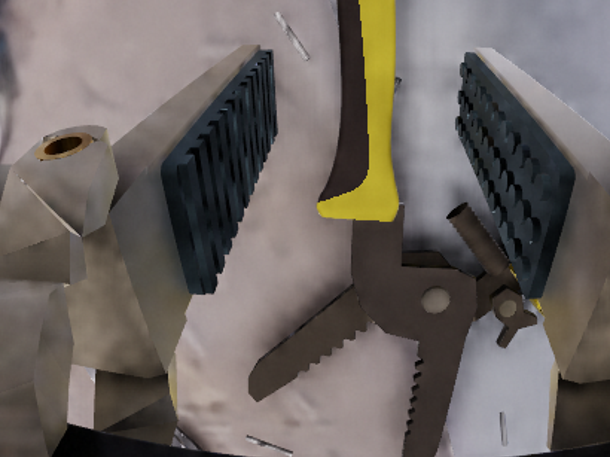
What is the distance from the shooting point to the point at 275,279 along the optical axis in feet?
0.435

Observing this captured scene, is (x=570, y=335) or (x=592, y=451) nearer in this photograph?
(x=592, y=451)

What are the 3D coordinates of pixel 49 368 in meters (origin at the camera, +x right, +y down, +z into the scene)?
(-0.013, 0.007, 0.021)

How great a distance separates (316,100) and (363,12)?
0.029 metres

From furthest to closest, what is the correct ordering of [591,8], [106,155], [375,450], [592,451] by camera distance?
1. [375,450]
2. [591,8]
3. [106,155]
4. [592,451]

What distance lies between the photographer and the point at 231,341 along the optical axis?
0.138 meters

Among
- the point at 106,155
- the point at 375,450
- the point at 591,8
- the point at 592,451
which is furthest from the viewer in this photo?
the point at 375,450

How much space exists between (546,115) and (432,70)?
63 millimetres

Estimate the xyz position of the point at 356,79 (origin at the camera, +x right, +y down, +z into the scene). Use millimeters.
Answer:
(12, -34, 104)

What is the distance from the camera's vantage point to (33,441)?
1.7cm

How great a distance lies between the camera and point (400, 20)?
0.112m

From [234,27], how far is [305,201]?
5.2 cm

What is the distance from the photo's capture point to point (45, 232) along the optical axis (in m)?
0.029

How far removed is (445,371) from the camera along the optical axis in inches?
4.71

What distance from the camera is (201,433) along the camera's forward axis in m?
0.147

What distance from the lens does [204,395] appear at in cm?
14.3

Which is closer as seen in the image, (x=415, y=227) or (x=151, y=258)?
(x=151, y=258)

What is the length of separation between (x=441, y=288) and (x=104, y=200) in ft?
0.308

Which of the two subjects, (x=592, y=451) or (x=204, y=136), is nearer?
(x=592, y=451)

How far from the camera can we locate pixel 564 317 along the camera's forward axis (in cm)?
4.7

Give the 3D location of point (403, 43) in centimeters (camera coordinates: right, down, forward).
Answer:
(2.5, -4.7, 11.3)

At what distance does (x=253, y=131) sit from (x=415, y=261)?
0.190 ft

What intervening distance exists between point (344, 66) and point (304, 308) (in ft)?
0.222
